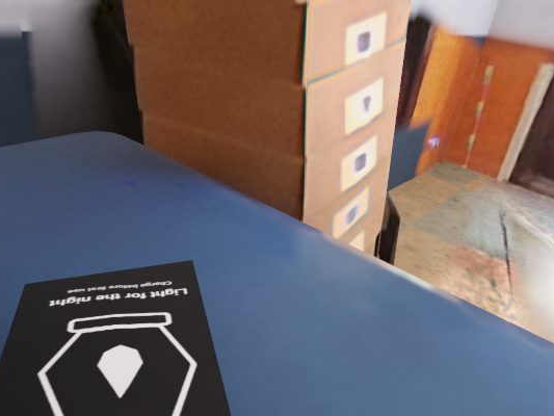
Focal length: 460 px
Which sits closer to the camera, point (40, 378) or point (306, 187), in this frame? point (40, 378)
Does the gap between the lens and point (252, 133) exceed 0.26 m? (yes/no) Yes
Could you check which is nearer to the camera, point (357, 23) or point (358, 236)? point (357, 23)
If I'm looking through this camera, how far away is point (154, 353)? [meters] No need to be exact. 0.17
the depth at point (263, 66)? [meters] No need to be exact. 0.55
